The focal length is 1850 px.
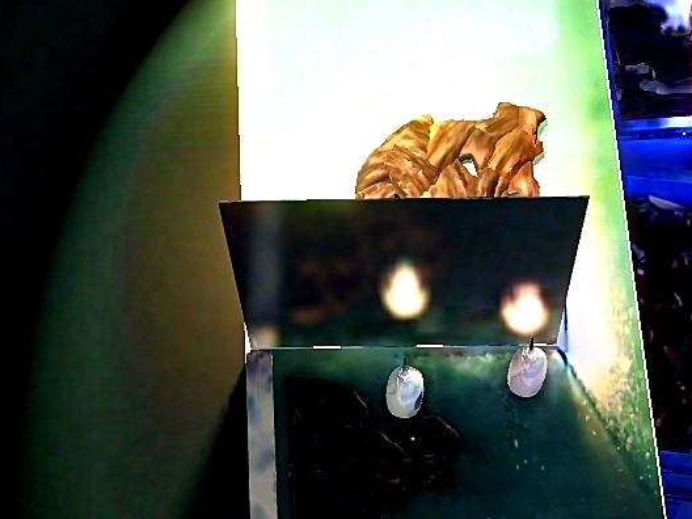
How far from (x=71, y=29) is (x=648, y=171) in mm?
754

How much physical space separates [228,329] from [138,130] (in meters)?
0.281

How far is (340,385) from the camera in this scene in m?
2.005

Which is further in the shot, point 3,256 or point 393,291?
point 3,256

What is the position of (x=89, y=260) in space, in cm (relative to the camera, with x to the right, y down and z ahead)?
(-29.0, 0.1, 210.2)

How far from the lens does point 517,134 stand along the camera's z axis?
2.136 m

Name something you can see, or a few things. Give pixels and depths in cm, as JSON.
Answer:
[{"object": "dark divider panel", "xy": [385, 250], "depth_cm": 178.2}, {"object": "blue supply bin", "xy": [669, 193], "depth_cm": 240.3}]

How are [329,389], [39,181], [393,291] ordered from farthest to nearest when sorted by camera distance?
[39,181], [329,389], [393,291]

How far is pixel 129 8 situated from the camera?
2251 millimetres

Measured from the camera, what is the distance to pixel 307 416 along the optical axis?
6.556 feet

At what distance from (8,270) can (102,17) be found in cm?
35.0

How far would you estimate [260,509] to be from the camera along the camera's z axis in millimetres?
1963

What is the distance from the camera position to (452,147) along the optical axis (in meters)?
2.125

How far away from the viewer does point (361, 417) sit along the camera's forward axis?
6.543 ft

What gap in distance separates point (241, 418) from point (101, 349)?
0.178 m

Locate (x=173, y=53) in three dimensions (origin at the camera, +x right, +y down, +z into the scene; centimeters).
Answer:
(-20.6, -24.7, 222.1)

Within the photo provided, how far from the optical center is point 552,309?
193.5cm

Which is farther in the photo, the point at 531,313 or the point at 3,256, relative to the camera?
the point at 3,256
